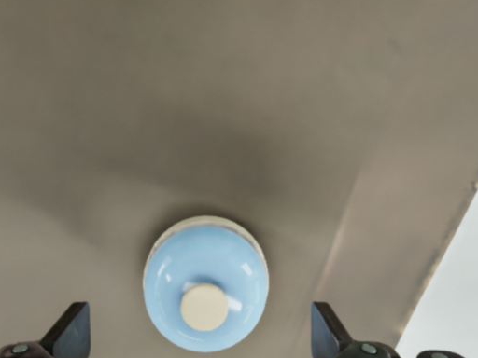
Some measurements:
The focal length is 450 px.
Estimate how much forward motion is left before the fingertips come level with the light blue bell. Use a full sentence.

Counting only the direction the gripper points, the light blue bell is ahead of the jaw tips by 1.6 centimetres.

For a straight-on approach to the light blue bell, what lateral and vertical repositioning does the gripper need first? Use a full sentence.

Depth aside, aligning with the light blue bell needs a move of 0.7 centimetres to the right and 1.9 centimetres up.

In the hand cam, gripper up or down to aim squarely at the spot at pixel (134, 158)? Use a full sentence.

Seen from the hand camera, aiming at the spot at pixel (134, 158) calls for a shift up.

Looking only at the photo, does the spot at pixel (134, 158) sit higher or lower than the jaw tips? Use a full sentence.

The spot at pixel (134, 158) is higher in the photo.

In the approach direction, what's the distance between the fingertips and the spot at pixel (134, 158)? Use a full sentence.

To be level with the spot at pixel (134, 158), the gripper must still advance 5.1 centimetres.

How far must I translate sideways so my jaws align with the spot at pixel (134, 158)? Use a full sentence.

The left/right displacement of the spot at pixel (134, 158) relative to the tool tip is 3.7 centimetres to the left.

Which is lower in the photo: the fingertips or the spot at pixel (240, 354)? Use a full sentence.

In the photo, the spot at pixel (240, 354) appears lower than the fingertips.

